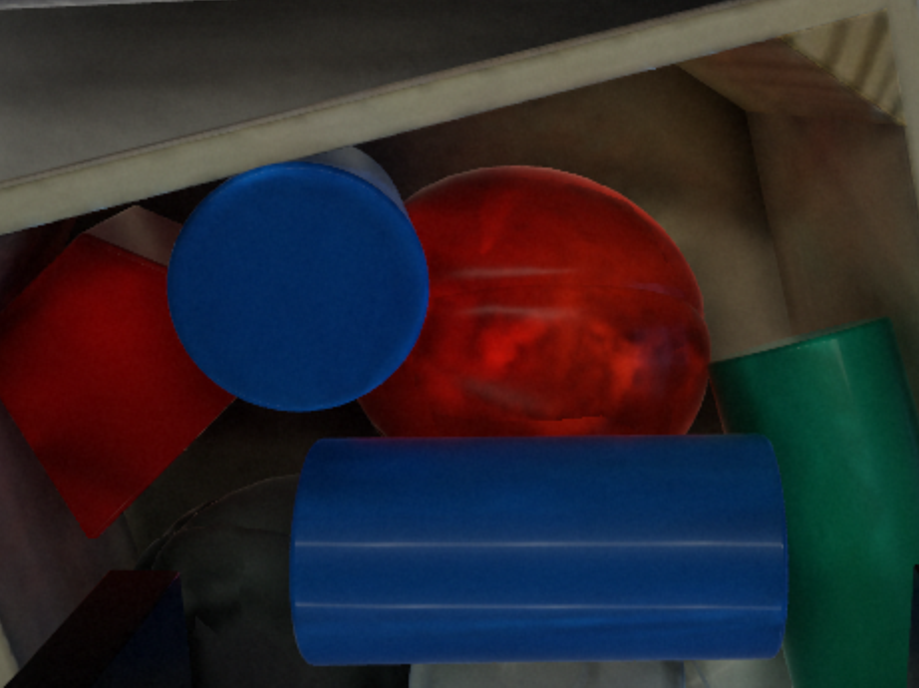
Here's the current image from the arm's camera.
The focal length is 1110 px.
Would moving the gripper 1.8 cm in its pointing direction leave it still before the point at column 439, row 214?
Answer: Yep.
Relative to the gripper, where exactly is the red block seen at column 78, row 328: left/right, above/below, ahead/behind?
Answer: Left 6.2 cm, up 3.1 cm, forward 1.9 cm.
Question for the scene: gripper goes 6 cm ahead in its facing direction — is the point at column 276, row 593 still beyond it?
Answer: Nope.
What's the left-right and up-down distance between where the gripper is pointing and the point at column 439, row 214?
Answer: Left 1.7 cm, up 4.4 cm.
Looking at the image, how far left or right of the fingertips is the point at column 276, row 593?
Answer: Left 4.0 cm.
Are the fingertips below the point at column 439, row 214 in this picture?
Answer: Yep.
